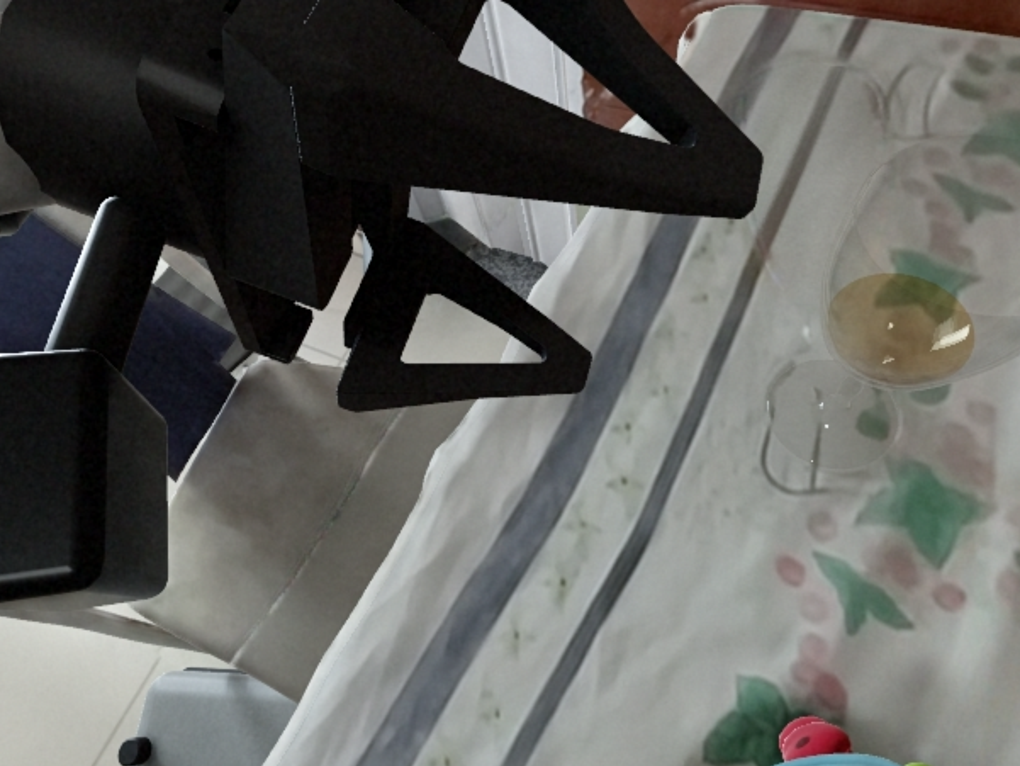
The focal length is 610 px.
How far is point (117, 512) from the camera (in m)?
0.106
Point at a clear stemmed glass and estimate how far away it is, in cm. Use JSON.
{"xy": [930, 225], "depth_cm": 27.1}
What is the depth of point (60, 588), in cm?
9.4
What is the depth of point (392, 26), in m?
0.082
